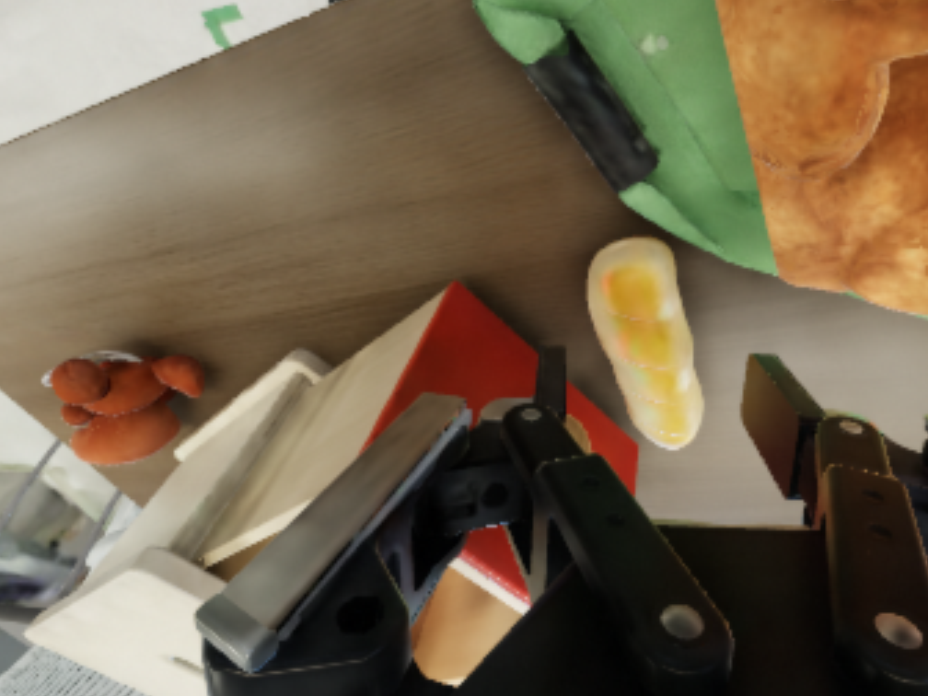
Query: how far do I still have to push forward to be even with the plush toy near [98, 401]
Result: 96 mm
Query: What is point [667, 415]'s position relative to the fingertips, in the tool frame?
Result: 15 mm right, 42 mm down, 49 mm forward
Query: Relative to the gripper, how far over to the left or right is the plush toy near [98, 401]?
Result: 252 mm left
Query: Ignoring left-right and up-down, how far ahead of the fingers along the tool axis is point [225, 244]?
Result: 88 mm
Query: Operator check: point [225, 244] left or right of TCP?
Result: left
